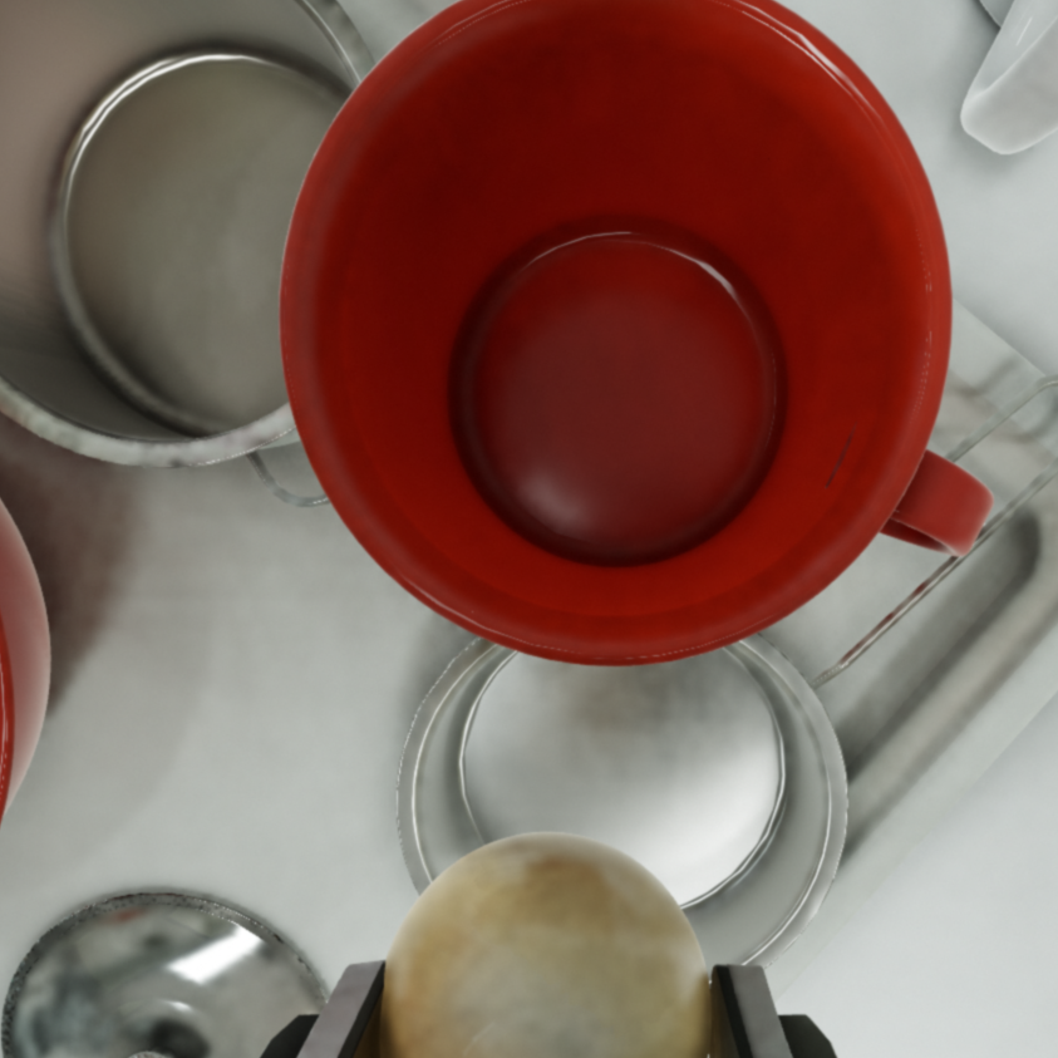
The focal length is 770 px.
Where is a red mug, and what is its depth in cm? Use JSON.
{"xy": [702, 393], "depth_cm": 18.1}
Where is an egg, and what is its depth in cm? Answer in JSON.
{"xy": [497, 1039], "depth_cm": 7.8}
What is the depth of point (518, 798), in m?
0.199
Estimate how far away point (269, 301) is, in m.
0.180
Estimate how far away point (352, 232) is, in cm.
10.7
